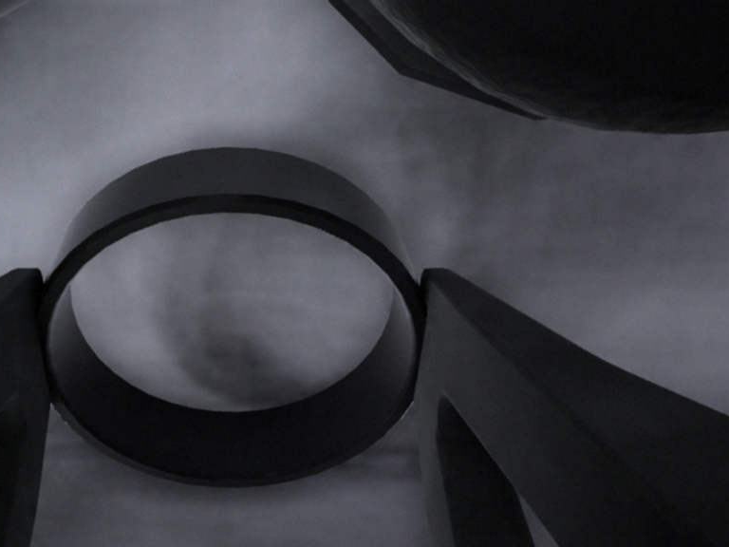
- width check, the black ring @ (224, 449) vs 0.08 m: is it wider
Answer yes or no.
- no
